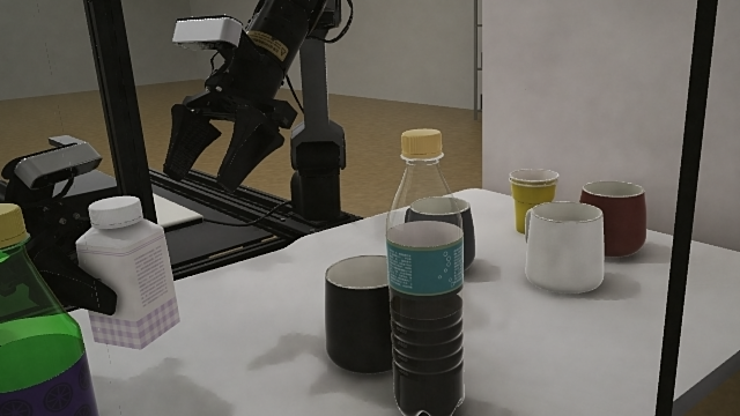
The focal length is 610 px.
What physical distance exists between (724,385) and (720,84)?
132.4 centimetres

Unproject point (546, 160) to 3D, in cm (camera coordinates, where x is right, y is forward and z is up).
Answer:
(30.3, 105.6, 8.3)

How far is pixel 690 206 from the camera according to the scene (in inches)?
17.34

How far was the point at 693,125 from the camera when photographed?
0.426 meters

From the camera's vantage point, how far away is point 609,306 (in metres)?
0.698

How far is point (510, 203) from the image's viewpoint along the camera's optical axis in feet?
3.561

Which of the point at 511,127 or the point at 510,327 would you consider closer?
the point at 510,327

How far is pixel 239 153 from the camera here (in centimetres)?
57.0

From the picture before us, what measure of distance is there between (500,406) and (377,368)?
4.71 inches

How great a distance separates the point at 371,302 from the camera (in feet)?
1.870

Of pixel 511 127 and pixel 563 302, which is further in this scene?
pixel 511 127

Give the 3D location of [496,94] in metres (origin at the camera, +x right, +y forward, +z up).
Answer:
(0.229, 1.112, 0.206)

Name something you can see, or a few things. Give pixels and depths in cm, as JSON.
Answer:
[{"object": "cola bottle", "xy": [416, 223], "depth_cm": 45.9}, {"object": "white mug", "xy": [578, 240], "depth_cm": 71.3}, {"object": "paper cup", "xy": [538, 173], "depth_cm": 95.5}]

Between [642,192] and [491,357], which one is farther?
[642,192]

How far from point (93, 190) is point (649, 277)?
109.0 centimetres

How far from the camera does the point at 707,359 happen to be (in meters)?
0.585

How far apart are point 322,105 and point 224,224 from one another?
0.373m

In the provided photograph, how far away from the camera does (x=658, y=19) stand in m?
0.851
